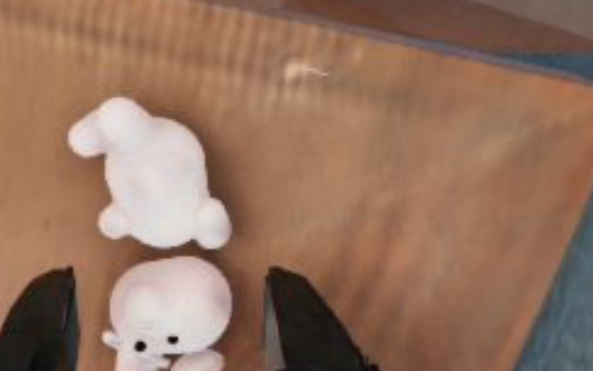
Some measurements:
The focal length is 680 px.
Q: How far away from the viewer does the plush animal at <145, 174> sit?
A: 18.7 centimeters
